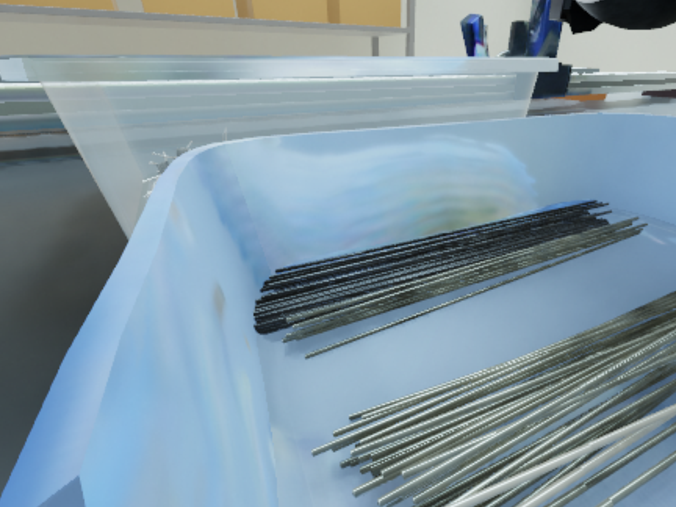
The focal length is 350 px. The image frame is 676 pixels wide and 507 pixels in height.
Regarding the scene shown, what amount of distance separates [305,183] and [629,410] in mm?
64

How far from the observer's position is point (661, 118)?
0.267ft

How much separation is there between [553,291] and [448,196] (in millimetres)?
32

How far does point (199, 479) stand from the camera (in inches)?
0.90

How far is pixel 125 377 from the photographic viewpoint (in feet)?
0.063

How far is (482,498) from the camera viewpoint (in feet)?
0.106

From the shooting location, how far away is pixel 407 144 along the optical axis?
7.4cm

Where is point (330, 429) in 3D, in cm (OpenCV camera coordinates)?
(0.0, 2.3, 4.7)

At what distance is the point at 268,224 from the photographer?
0.072 meters

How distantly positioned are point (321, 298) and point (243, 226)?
0.020 meters

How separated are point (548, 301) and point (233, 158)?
66 millimetres

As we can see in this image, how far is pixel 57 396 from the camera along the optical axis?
0.056 feet

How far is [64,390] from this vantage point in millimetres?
17

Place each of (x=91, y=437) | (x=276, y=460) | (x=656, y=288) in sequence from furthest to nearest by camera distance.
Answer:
(x=656, y=288), (x=276, y=460), (x=91, y=437)

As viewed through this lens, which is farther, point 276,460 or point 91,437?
point 276,460

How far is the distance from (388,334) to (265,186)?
0.119 feet

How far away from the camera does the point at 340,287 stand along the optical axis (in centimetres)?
7.1

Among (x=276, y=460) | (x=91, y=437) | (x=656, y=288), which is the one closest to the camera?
(x=91, y=437)

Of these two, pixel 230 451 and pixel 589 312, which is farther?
pixel 589 312

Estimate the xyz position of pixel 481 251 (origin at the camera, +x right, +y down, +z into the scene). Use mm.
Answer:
(34, -1, 77)

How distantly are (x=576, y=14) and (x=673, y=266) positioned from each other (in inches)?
3.16

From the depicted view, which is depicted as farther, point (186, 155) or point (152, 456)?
point (186, 155)

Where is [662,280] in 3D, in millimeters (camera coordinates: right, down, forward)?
(72, 6, 66)
